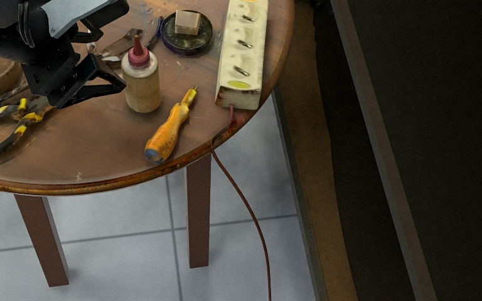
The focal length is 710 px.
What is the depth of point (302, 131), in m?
1.29
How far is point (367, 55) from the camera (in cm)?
88.7
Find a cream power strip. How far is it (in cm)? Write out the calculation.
Position in the image: (246, 47)
Edge pixels: (221, 51), (264, 55)
Apparent span = sqrt((264 - 221)^2 + (55 - 51)^2) = 43 px
True span ≈ 5.5 cm
Distance from the camera = focal length * true span / apparent span = 710 * 5.5 / 43 = 90.8 cm
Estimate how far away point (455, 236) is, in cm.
76.8
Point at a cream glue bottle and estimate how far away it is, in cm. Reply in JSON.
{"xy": [150, 99], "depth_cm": 84.8}
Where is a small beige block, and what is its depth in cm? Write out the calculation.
Position in the image: (189, 27)
Edge pixels: (175, 21), (199, 24)
Apparent span = sqrt((199 - 175)^2 + (24 - 21)^2) = 24 px
True span ≈ 3.1 cm
Distance from the camera = focal length * true span / apparent span = 710 * 3.1 / 24 = 91.7 cm
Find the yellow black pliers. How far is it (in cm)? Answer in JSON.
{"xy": [37, 113], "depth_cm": 84.3}
